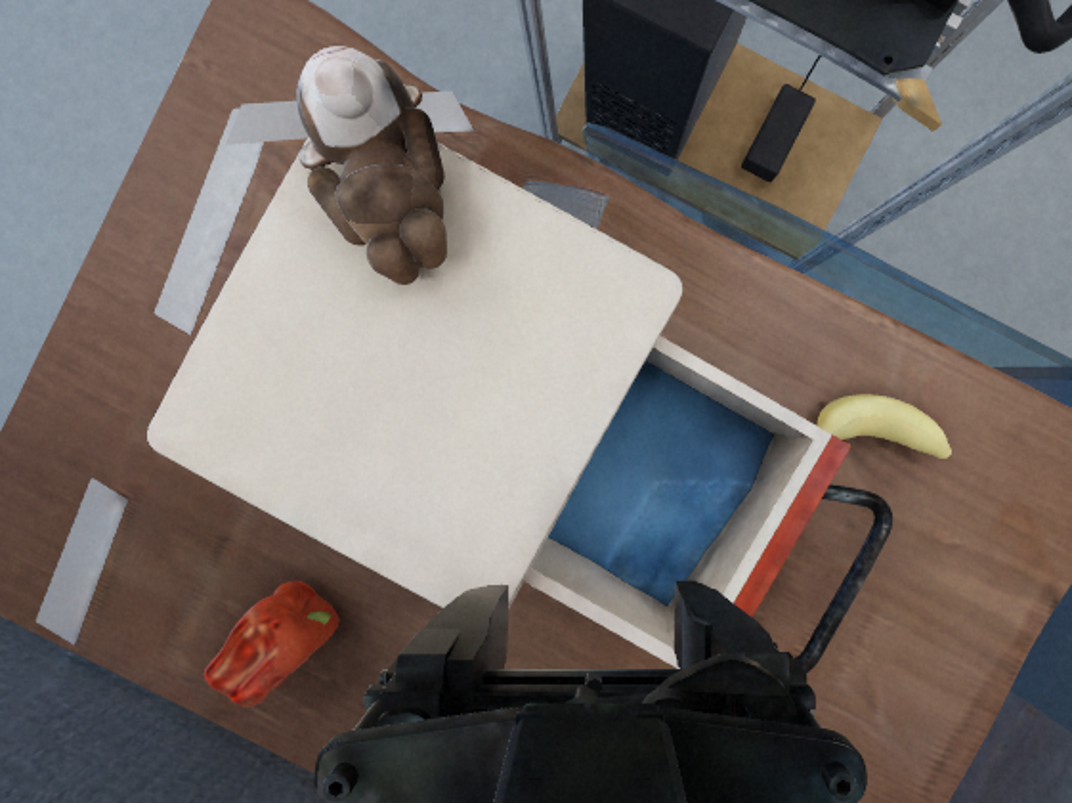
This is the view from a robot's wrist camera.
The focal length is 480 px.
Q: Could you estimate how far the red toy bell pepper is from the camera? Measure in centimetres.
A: About 24.4 centimetres from the camera.
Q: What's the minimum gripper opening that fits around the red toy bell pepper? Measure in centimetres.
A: Just about 3.8 centimetres.
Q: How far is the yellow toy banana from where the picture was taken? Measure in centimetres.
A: Maybe 25.8 centimetres.
